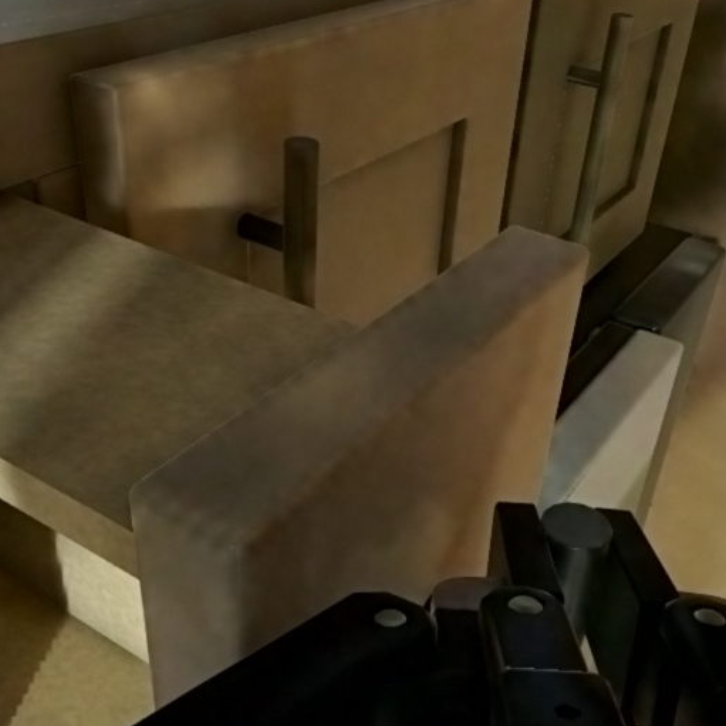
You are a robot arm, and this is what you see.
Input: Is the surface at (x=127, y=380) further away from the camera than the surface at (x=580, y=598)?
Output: yep
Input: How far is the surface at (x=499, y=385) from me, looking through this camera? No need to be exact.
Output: 17 centimeters
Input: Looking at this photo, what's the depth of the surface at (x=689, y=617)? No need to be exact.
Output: 12 centimeters
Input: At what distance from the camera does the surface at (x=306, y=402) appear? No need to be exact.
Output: 13 centimeters
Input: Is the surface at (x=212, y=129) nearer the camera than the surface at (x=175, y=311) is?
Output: nope
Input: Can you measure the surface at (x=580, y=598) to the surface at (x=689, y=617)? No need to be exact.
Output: 3 centimeters
